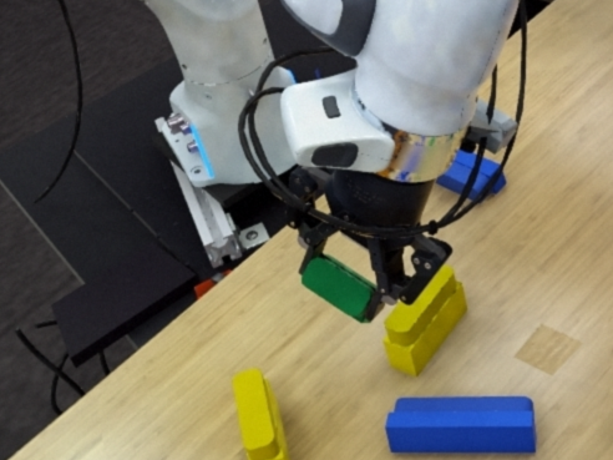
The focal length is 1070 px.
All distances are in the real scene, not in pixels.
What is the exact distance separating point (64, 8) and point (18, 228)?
1.61 meters

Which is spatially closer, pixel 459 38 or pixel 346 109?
pixel 459 38

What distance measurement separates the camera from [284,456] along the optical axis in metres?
0.94

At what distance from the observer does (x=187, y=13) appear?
117.1 cm

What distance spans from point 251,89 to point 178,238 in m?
0.23

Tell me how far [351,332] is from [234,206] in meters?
0.36

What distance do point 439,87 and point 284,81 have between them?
63.2cm

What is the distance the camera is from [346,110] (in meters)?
0.74

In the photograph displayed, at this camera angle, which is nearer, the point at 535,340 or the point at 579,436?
the point at 579,436

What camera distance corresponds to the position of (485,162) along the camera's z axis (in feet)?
3.82

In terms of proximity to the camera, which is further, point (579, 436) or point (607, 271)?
point (607, 271)

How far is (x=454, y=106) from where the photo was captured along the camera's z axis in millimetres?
714

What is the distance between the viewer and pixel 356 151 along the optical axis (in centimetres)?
73.5

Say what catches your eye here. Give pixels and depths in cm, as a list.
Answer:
- green block (346, 289): 88.4 cm
- long blue block (457, 430): 91.8 cm
- black rectangular slab (133, 301): 128.7 cm

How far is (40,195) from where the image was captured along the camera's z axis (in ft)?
4.85

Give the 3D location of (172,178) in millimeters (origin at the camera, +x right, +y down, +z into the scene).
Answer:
(-183, -70, 1463)

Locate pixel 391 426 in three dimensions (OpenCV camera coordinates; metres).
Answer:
(0.075, 0.172, 0.933)

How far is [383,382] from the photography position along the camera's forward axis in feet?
3.34
